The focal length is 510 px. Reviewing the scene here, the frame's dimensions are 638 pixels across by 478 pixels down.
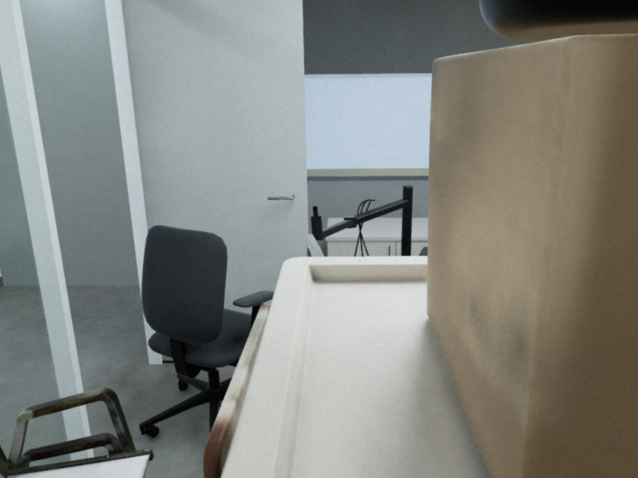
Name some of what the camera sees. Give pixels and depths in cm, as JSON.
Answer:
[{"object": "office chair", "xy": [200, 325], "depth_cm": 221.4}]

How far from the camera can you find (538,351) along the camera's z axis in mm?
151

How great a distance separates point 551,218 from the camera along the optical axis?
0.14 m

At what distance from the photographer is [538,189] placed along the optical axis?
0.478 ft

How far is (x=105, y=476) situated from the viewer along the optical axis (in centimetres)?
154.7

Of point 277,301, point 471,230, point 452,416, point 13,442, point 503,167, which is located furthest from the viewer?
point 13,442

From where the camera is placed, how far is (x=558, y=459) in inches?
6.33

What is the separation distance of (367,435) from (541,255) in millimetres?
127

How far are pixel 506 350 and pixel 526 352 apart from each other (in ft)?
0.06

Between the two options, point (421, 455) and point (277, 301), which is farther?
point (277, 301)

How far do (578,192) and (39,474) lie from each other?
6.075 feet

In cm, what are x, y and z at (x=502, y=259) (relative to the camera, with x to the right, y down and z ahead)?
(6.4, 0.7, 17.9)

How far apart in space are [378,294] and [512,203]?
216 millimetres

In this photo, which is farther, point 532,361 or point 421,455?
point 421,455

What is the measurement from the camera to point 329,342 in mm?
312

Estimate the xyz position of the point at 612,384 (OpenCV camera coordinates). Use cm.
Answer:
(8.7, 4.3, 15.2)

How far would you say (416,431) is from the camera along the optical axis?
23.4 centimetres

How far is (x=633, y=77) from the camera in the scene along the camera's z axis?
0.413 ft
